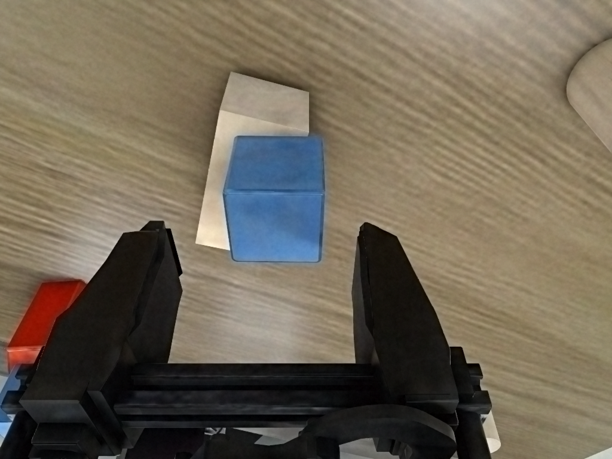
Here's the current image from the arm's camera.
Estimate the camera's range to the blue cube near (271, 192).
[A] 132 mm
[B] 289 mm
A

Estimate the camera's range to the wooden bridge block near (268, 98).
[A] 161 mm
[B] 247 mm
A

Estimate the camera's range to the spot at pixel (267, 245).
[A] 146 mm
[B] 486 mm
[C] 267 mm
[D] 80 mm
A

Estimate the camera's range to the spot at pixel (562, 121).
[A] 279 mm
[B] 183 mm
B

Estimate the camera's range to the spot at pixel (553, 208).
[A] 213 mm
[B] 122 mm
A

